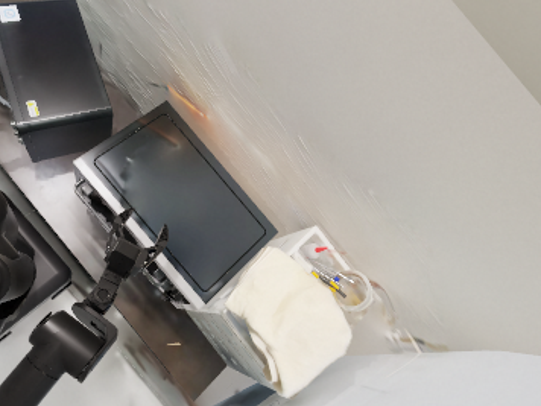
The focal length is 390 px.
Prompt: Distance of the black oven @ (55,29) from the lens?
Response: 109.9cm

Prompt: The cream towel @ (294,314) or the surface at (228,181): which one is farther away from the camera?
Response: the surface at (228,181)

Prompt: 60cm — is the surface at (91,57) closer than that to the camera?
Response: no

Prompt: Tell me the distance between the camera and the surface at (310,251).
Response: 104.5cm

